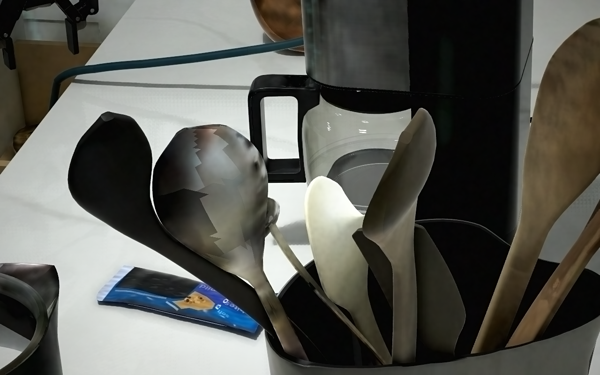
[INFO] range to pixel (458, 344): 103.1 cm.
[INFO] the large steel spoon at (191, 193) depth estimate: 83.3 cm.
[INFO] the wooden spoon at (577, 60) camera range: 93.3 cm.
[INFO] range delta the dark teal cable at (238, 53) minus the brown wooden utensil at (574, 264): 57.7 cm.
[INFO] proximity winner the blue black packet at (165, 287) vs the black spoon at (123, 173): The black spoon.
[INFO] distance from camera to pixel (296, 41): 149.6 cm.
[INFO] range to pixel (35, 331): 79.1 cm.
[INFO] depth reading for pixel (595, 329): 95.5 cm.
